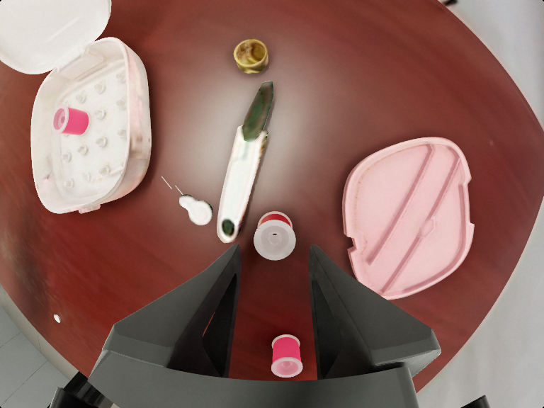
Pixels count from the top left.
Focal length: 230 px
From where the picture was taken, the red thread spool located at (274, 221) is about 0.122 metres away.
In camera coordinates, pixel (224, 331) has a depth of 0.088 metres.
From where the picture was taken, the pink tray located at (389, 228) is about 0.147 metres away.
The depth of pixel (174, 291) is 0.064 metres.
